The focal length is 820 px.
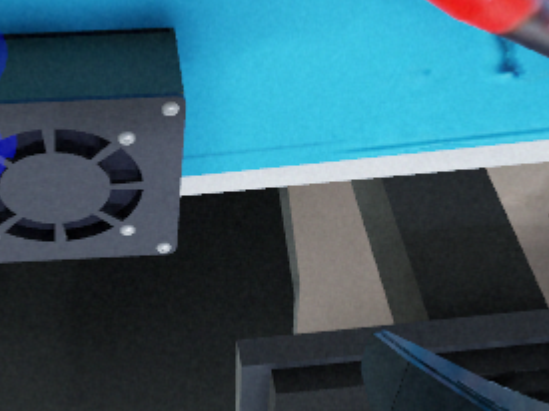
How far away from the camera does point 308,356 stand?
34.1 cm

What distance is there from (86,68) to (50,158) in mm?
23

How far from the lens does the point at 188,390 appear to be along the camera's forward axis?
1125mm

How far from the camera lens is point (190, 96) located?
21.6 centimetres

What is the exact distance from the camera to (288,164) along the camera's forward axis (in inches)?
9.66

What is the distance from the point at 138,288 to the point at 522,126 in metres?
0.69

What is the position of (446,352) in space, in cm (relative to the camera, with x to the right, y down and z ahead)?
(6.7, 5.9, 35.2)

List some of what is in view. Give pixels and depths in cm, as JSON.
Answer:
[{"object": "dark grey cooling fan", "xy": [2, 130], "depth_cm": 17.9}]

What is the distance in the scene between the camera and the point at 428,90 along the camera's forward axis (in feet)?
0.76

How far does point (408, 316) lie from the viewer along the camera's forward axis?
1.350 ft

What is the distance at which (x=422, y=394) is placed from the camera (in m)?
0.13

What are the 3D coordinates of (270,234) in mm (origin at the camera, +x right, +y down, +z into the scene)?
(-6, 30, 879)

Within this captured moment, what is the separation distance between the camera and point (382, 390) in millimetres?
145
